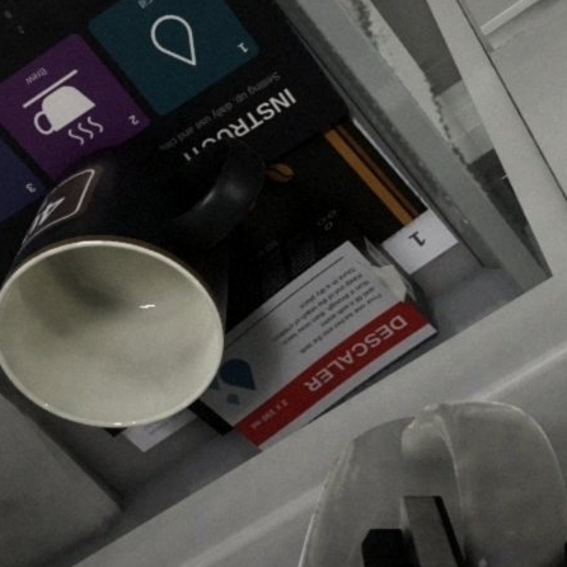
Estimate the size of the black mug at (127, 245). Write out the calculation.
Physical span ≈ 12.2 cm
Edge pixels: (86, 424), (151, 146)
Span in pixels = √((151 - 86)² + (424 - 146)²) = 285 px
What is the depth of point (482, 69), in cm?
52.1
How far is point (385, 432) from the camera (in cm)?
22.5
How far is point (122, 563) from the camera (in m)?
0.344
